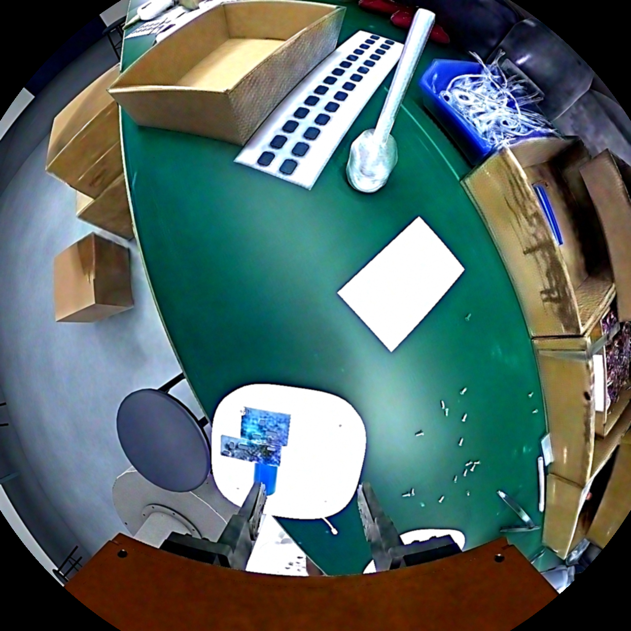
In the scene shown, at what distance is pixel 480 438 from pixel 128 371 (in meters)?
1.262

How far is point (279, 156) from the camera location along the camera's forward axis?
0.191m

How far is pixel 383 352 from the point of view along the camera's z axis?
7.39 inches

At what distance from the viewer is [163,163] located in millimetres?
192

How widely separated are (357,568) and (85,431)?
1.577 meters

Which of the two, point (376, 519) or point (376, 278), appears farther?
point (376, 278)

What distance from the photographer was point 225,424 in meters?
0.177

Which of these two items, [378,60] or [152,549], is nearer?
[152,549]

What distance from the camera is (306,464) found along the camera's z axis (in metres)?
0.178

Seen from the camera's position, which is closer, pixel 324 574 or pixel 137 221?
pixel 137 221

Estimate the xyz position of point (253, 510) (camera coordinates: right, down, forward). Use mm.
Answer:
(-33, 105, 107)

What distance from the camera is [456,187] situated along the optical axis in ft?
0.635

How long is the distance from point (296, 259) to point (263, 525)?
1151 millimetres

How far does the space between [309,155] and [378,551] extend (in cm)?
27.3

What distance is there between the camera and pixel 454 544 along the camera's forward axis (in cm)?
6.1

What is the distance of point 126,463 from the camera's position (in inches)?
35.95

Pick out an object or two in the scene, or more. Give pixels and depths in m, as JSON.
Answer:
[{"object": "empty cardboard box", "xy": [215, 59], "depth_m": 0.194}, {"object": "cardboard bin", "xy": [563, 420], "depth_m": 0.160}, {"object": "stool", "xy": [183, 443], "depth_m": 0.503}, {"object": "white paper card", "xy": [383, 303], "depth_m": 0.187}, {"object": "whitish brush", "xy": [378, 166], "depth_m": 0.150}]

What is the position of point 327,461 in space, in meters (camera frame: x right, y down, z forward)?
(0.010, 0.116, 0.182)
